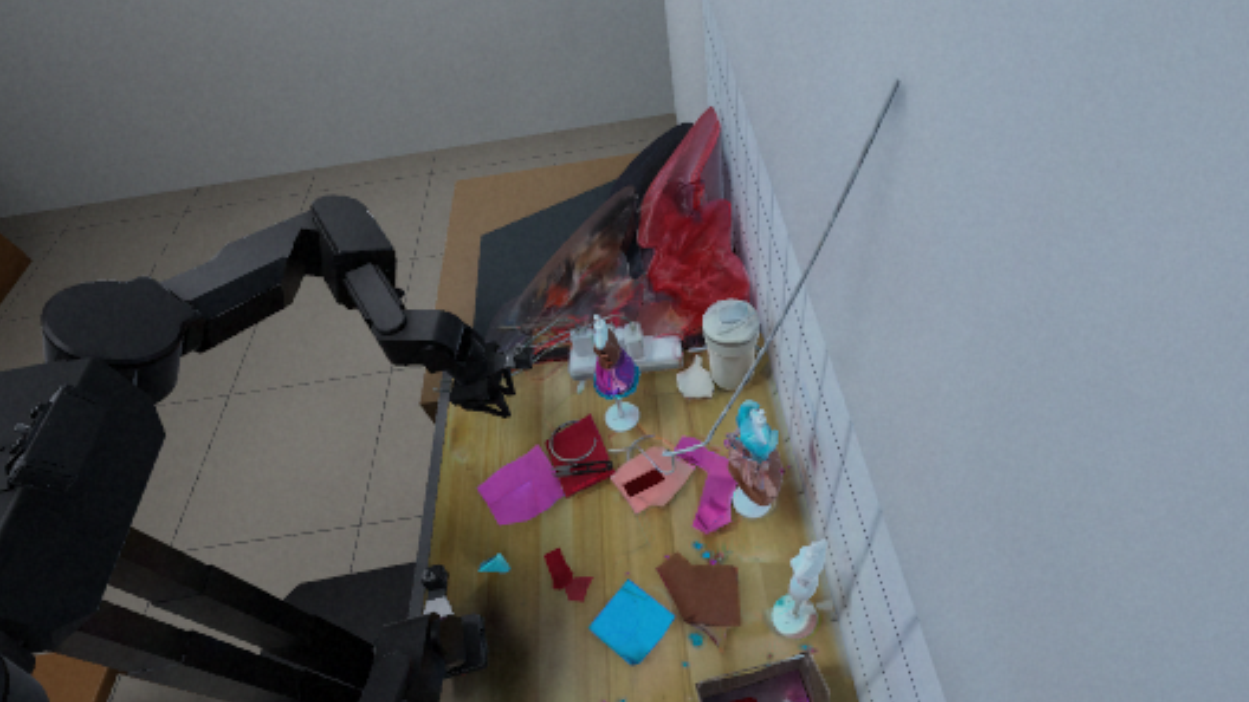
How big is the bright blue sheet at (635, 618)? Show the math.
True span ≈ 9.3 cm
Edges: (610, 649), (653, 598)
Span in the image = √((653 - 610)² + (649 - 598)²) = 67 px
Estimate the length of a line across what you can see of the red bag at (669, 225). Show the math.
True span ≈ 20.2 cm
Edges: (636, 232), (730, 214)
Span in the image = √((730 - 636)² + (232 - 214)²) = 96 px
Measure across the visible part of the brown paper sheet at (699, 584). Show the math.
True span ≈ 14.2 cm
Edges: (668, 558), (742, 621)
Span in the image = √((742 - 668)² + (621 - 558)²) = 97 px
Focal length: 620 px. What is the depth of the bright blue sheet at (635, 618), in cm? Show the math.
Distance from the camera = focal length · true span / span in the image = 620 · 9.3 / 67 = 86.1 cm
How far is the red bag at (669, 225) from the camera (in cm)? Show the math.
Distance from the camera = focal length · true span / span in the image = 620 · 20.2 / 96 = 130.5 cm
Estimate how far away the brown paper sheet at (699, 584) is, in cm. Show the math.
Distance from the camera = focal length · true span / span in the image = 620 · 14.2 / 97 = 90.8 cm
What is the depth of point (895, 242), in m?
0.456
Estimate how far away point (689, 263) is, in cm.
122.7
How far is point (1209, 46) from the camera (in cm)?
18.6
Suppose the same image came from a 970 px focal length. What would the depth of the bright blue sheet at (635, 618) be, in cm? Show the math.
Distance from the camera = focal length · true span / span in the image = 970 · 9.3 / 67 = 134.6 cm
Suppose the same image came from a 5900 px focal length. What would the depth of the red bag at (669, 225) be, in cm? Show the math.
Distance from the camera = focal length · true span / span in the image = 5900 · 20.2 / 96 = 1241.5 cm
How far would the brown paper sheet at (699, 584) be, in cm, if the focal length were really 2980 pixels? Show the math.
Distance from the camera = focal length · true span / span in the image = 2980 · 14.2 / 97 = 436.2 cm
